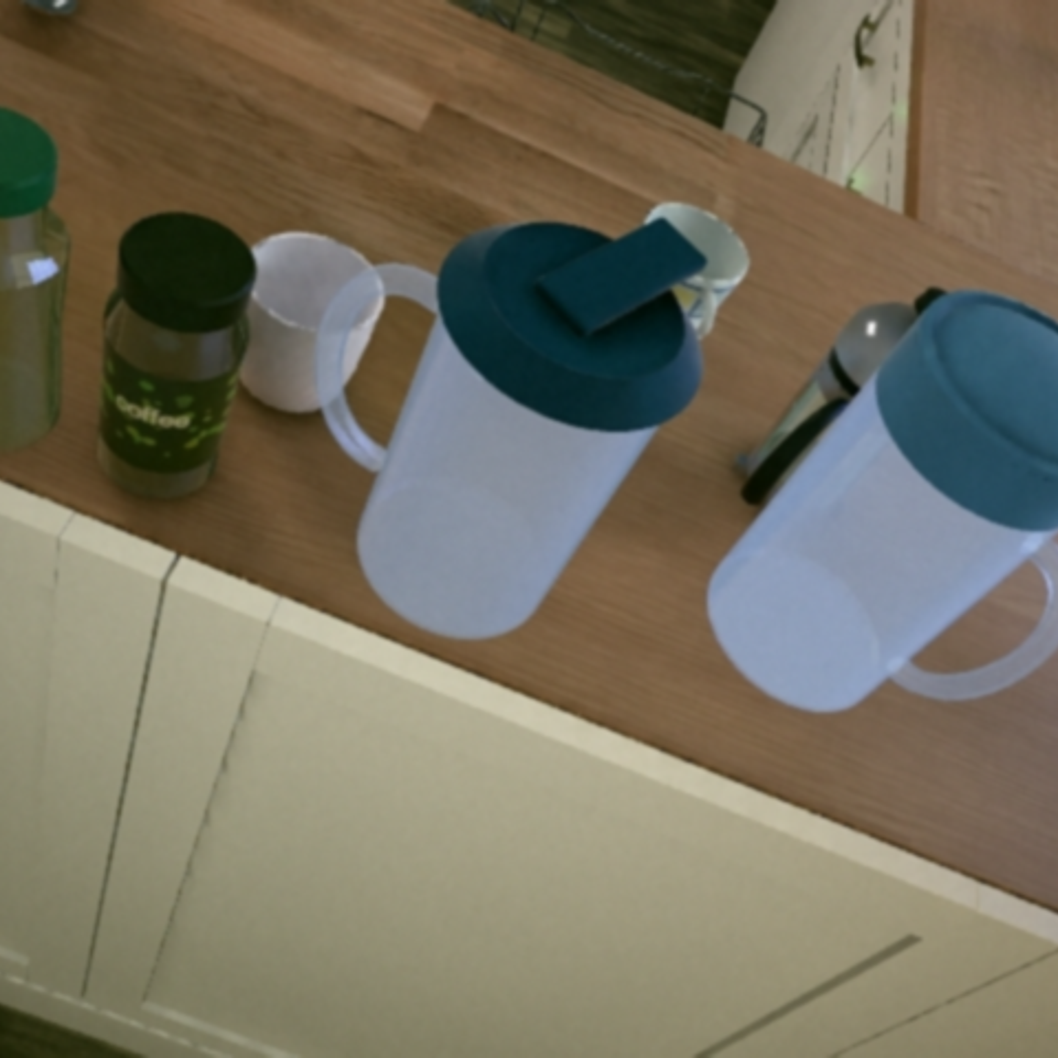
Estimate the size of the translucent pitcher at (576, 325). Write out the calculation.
Physical size ≈ 11.8 cm
Opposite edges: (445, 325), (692, 325)
Apparent size = 692 - 445 = 247 px
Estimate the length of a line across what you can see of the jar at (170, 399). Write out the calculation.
Physical size ≈ 6.6 cm
Opposite edges: (99, 385), (228, 411)
Apparent size = √((228 - 99)² + (411 - 385)²) = 132 px
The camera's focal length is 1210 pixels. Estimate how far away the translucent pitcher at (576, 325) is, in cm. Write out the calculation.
Distance from the camera = focal length × physical size / apparent size = 1210 × 11.8 / 247 = 57.8 cm
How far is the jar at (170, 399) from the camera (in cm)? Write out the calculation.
Distance from the camera = focal length × physical size / apparent size = 1210 × 6.6 / 132 = 60.5 cm
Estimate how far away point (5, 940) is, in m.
1.187
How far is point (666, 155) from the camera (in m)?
1.043
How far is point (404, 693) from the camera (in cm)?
66.9
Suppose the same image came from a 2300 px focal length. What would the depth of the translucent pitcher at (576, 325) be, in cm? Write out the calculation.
Distance from the camera = focal length × physical size / apparent size = 2300 × 11.8 / 247 = 109.9 cm
